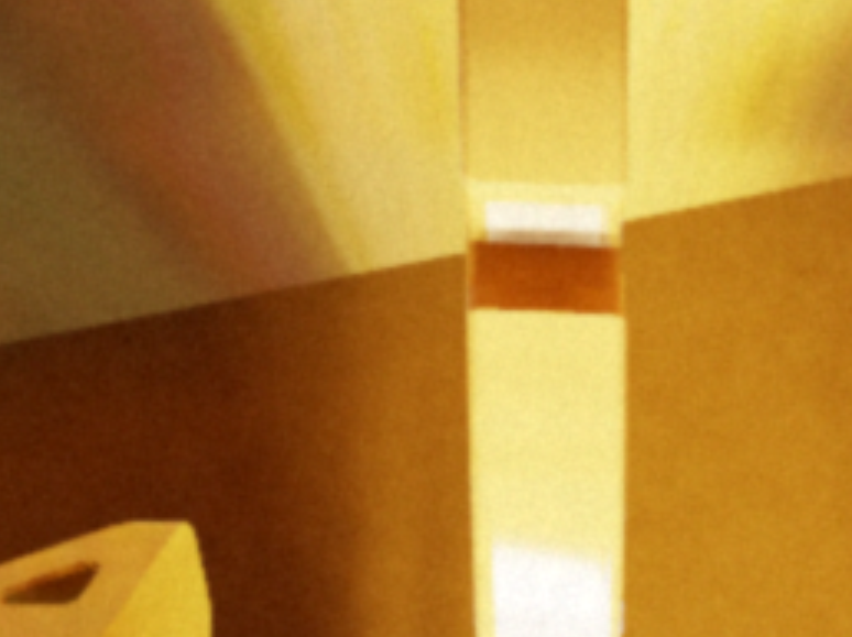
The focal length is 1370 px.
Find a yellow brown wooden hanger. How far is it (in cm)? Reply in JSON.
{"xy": [549, 384], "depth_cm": 12.4}
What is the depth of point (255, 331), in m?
1.243
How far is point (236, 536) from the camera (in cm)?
119.6
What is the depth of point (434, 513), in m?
1.197
